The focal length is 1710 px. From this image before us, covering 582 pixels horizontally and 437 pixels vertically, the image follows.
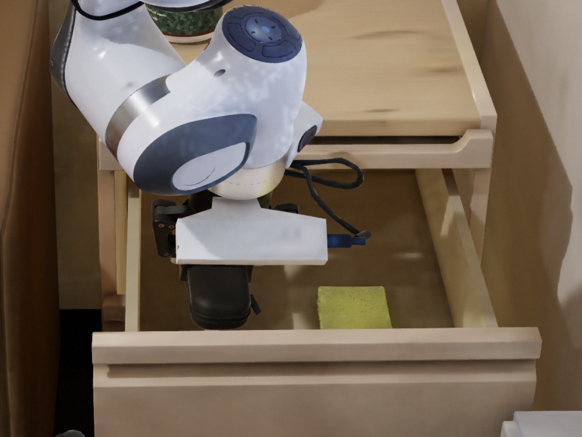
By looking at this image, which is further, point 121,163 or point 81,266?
point 81,266

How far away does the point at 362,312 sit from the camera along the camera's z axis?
1.676 m

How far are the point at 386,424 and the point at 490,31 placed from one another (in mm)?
845

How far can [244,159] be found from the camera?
143.3 cm

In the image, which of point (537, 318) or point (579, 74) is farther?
point (537, 318)

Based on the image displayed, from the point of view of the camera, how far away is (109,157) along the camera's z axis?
165.8cm

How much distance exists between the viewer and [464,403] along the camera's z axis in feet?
4.953

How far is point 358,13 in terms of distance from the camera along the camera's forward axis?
188.4 centimetres

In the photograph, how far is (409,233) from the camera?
6.057 ft

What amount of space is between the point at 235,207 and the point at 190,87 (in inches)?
6.37

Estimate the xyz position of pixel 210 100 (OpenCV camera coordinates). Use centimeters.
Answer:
(-6.5, -9.5, 138.6)

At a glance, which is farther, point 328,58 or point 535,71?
point 535,71

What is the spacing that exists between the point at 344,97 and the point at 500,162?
49.7 cm

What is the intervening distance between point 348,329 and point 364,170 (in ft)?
1.619

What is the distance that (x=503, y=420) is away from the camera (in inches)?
59.97

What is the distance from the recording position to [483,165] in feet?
5.557

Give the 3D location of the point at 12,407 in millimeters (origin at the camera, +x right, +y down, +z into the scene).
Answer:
(-273, 185, 1674)

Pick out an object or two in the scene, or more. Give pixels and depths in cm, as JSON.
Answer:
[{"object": "black case", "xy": [225, 284], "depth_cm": 162.0}]
